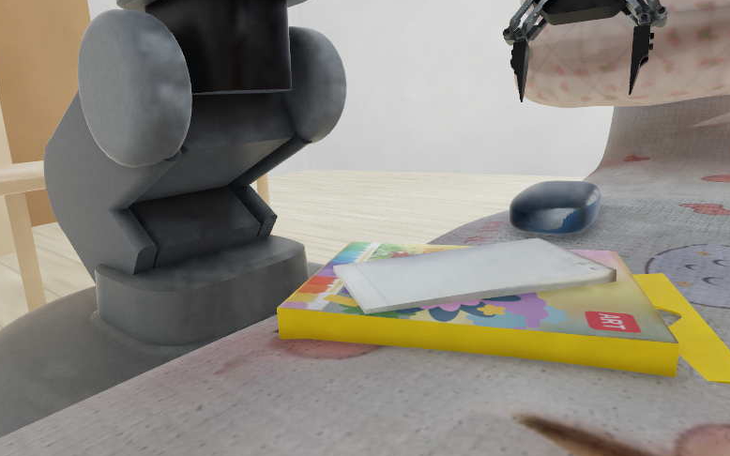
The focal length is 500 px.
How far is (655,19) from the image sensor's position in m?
0.473

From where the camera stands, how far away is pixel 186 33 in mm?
462

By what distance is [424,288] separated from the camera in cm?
25.6

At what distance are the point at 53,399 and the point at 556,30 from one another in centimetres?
82.3

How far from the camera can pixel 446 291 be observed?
0.251 meters

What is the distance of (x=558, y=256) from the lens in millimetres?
291

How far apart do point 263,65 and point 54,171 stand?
0.363 meters

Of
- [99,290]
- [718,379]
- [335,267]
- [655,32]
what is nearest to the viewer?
[718,379]

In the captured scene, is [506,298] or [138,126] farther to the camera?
[138,126]

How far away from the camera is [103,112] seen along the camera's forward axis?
1.453 ft

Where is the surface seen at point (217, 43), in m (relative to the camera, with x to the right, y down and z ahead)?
(-0.142, -0.174, 0.459)

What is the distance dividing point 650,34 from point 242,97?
403mm

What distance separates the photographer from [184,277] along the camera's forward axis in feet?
1.765

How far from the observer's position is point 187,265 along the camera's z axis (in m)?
0.582

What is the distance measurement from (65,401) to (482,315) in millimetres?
419

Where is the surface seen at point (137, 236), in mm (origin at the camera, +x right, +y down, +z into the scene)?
(-259, 10, 539)

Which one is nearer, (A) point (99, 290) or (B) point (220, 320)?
(B) point (220, 320)
